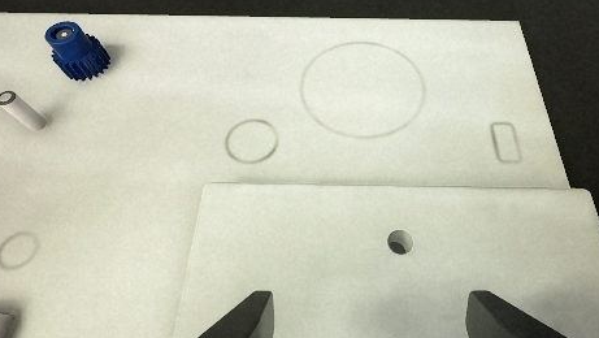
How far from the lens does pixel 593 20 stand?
0.199 meters

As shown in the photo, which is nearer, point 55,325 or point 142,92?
point 55,325

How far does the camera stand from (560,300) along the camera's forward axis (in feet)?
0.362

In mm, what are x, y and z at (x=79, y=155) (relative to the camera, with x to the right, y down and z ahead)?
(-97, -6, 173)

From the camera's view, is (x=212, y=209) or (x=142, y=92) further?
(x=142, y=92)

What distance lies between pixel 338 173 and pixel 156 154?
8.2 cm

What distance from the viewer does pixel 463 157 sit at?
15.5cm

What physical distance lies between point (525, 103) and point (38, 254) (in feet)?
0.729

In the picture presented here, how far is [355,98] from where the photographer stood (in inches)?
6.96

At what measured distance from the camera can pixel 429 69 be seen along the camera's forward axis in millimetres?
182

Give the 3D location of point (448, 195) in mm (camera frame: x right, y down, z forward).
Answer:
(58, 10, 133)

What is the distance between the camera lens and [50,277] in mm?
146

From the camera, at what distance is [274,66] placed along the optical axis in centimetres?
19.1

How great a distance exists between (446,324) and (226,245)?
0.261 ft

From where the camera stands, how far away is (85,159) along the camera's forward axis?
17.2 centimetres

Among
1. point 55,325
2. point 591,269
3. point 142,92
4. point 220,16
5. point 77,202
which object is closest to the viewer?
point 591,269

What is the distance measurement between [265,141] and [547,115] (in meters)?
0.135

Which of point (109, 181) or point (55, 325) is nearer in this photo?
point (55, 325)

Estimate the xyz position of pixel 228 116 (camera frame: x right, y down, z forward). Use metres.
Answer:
(-0.033, -0.025, 0.177)

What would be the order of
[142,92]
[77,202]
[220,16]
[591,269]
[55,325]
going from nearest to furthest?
[591,269]
[55,325]
[77,202]
[142,92]
[220,16]

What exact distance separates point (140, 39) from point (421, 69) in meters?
0.151

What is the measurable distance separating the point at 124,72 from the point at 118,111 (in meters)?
0.025

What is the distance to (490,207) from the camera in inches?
5.06
